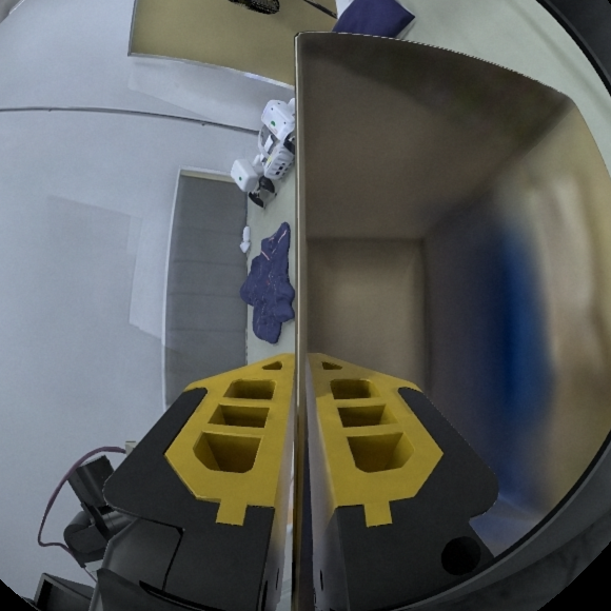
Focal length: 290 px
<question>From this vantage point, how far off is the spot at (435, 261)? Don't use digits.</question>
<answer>Twenty-eight centimetres</answer>
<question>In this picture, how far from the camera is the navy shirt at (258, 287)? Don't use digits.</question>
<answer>One hundred two centimetres</answer>
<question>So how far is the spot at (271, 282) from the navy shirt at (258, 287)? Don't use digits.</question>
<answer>Eight centimetres</answer>
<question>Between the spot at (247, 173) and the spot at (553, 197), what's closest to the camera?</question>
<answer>The spot at (553, 197)</answer>
